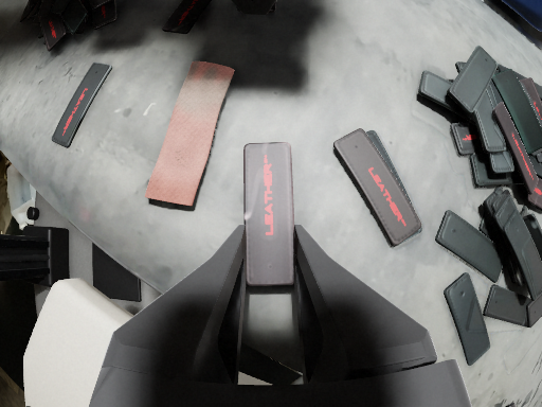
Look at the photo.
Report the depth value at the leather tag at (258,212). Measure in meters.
0.119 m
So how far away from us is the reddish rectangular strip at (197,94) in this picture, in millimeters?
143 mm
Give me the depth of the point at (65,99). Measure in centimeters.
15.2 cm
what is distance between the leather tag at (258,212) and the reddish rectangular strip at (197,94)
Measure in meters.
0.079 m
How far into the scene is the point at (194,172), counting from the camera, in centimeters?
13.7 cm
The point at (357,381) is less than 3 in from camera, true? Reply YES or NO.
YES
